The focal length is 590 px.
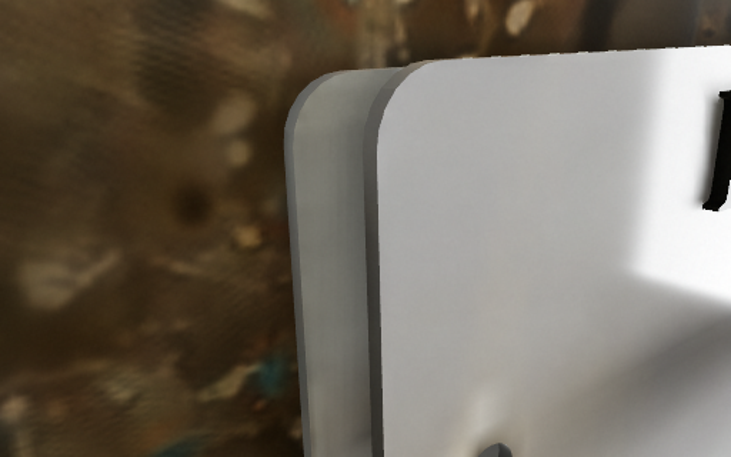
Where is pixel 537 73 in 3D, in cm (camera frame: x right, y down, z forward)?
(2.4, -2.1, 8.0)

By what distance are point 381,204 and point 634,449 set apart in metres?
0.09

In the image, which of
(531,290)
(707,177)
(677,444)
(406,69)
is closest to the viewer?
(406,69)

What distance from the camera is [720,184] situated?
114mm

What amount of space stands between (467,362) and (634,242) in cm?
4.1

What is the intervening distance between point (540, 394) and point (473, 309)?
0.086 feet

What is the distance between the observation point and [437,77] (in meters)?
0.07

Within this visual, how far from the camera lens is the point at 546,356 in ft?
0.32

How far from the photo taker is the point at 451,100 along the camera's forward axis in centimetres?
7.3

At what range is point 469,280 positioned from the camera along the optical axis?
0.08 m

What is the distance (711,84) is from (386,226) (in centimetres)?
7.5

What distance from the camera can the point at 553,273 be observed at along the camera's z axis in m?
0.09

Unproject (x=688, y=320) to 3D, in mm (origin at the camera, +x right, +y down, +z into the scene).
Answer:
(68, 19, 124)

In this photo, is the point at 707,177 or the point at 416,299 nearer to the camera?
the point at 416,299

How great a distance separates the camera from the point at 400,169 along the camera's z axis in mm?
71

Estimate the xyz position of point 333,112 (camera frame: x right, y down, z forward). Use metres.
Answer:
(-0.005, -0.017, 0.085)

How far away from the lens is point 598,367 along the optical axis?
10.8 centimetres

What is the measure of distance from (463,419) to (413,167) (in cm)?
4.1

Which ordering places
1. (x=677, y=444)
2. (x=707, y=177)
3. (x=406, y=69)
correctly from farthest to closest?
1. (x=677, y=444)
2. (x=707, y=177)
3. (x=406, y=69)

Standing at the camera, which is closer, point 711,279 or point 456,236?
point 456,236

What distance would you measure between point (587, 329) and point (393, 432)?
0.04m

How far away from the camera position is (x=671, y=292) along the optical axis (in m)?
0.12

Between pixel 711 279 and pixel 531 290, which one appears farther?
pixel 711 279
